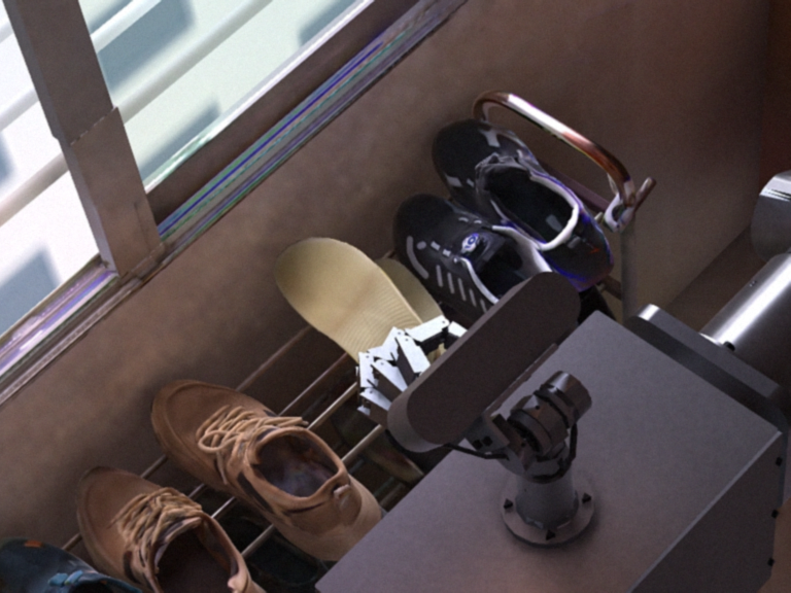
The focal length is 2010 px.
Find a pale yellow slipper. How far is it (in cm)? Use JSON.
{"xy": [356, 284], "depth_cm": 216.3}
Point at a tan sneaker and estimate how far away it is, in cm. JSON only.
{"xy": [278, 452], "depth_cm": 219.3}
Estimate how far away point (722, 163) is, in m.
3.041
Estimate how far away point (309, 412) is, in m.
2.415
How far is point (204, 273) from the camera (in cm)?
218.8
